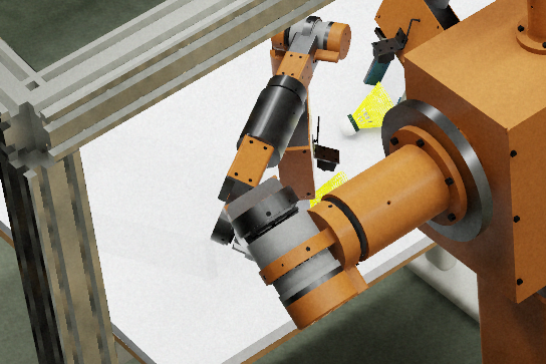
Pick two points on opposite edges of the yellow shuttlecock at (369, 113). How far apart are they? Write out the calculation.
Physical span: about 7.9 cm
Endpoints: (347, 135), (388, 96)
Apparent span = sqrt((388 - 347)^2 + (135 - 96)^2) = 57 px
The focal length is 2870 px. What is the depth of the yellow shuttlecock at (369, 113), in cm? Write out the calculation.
Distance = focal length * physical span / apparent span = 2870 * 7.9 / 57 = 397.8 cm
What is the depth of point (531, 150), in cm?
304.3
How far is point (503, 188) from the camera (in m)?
3.06
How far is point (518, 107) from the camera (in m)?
3.02
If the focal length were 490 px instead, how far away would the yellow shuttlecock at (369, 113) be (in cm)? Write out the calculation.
Distance = focal length * physical span / apparent span = 490 * 7.9 / 57 = 67.9 cm
